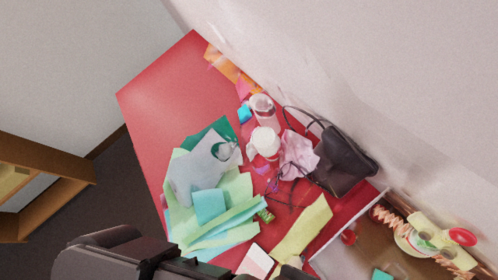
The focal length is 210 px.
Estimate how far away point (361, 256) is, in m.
0.512
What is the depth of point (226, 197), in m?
0.697
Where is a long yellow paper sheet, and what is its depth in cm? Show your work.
Position in the image: (309, 222)
Opposite edges: (278, 261), (326, 202)
Size in pixels = sqrt((326 - 278)**2 + (261 - 202)**2) = 76 px
Physical size ~ 21.1 cm
Distance = focal length * physical size / size in pixels = 210 * 21.1 / 76 = 58.3 cm
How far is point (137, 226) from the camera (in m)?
1.662
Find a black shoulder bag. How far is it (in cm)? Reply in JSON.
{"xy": [329, 161], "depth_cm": 54.0}
